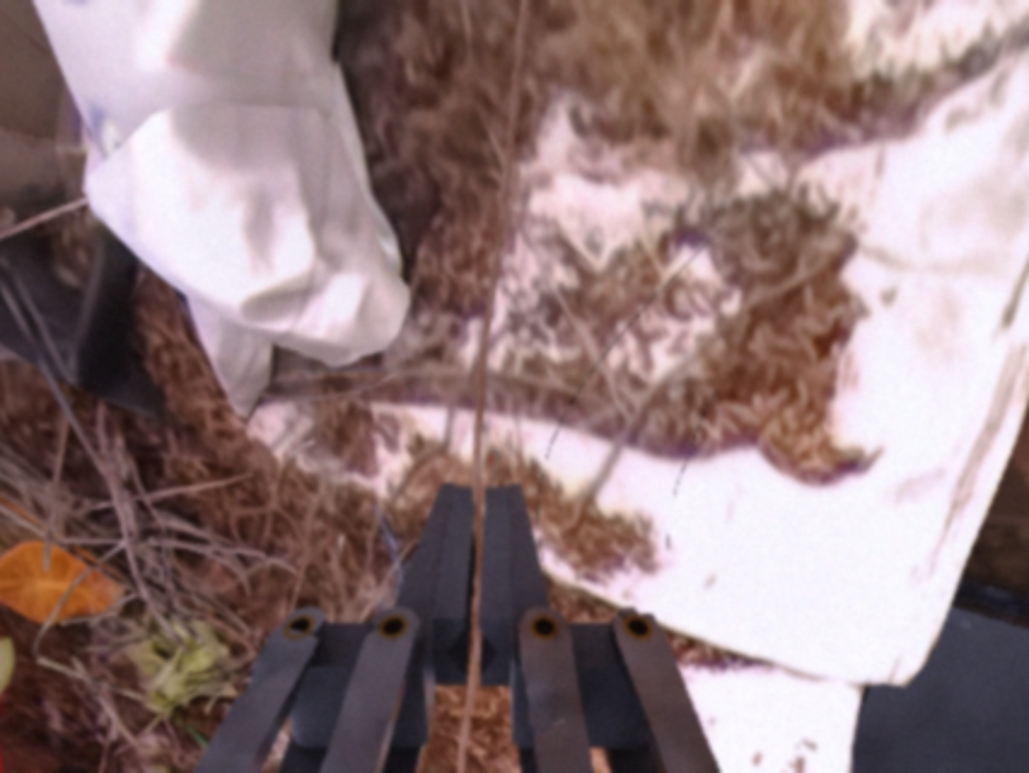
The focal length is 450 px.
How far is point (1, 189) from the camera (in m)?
0.247
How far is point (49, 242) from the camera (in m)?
0.232
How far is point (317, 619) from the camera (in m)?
0.094
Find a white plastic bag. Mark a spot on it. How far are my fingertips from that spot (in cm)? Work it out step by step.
Where the fingertips would meet: pixel (481, 518), depth ≈ 15.5 cm
White plastic bag: pixel (177, 177), depth ≈ 14.0 cm
Forward = object depth − fingertip depth = 14.0 − 15.5 = -1.5 cm
Right of the fingertips ≈ -9.4 cm
Down from the fingertips ≈ -11.0 cm
Distance = √(forward² + right² + down²) = √((-1.5)² + (-9.4)² + (-11.0)²) = 14.5 cm
